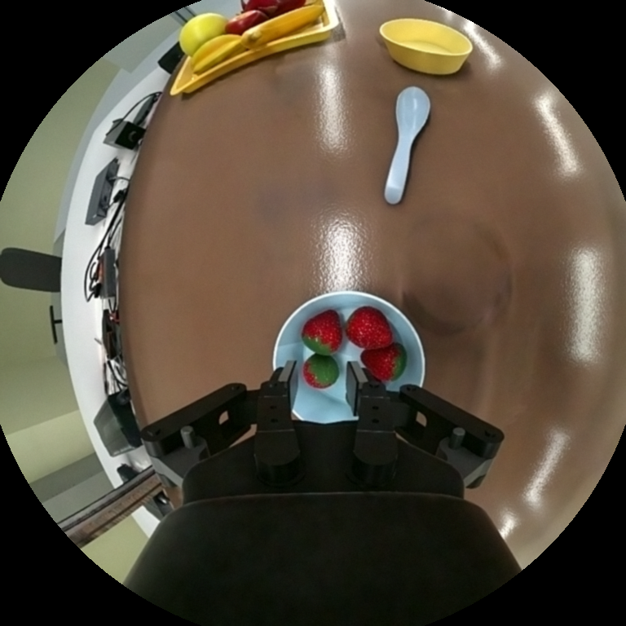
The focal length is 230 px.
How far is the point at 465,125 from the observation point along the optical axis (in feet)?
0.49

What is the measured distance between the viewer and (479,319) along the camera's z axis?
6.77 inches

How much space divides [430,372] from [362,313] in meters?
0.09

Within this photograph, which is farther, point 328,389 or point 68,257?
point 68,257

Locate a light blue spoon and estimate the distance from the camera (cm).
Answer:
(410,116), 16.4 cm

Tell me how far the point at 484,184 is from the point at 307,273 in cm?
20.5

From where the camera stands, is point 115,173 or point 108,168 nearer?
point 108,168

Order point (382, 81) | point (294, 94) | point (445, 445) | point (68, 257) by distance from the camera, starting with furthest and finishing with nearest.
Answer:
point (68, 257)
point (294, 94)
point (382, 81)
point (445, 445)

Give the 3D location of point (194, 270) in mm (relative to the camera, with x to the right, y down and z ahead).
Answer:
(-149, -54, 258)

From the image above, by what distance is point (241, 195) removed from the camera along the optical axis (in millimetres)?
231

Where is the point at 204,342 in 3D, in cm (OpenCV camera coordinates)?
(-13.5, 3.7, 26.1)

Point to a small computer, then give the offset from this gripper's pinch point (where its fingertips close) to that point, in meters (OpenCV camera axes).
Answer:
(99, 188), offset (-0.542, -0.354, 0.182)

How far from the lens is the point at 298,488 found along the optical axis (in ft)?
0.15

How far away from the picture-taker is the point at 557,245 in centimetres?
13.4

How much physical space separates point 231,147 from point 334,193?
0.17 metres

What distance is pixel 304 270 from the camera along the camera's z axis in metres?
0.22

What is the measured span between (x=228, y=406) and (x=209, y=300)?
0.19 meters

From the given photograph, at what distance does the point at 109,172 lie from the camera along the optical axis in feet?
1.07

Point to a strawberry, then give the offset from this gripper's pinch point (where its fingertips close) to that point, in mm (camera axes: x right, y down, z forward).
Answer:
(319,366), offset (-1, 1, 37)

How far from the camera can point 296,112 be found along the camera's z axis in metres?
0.20
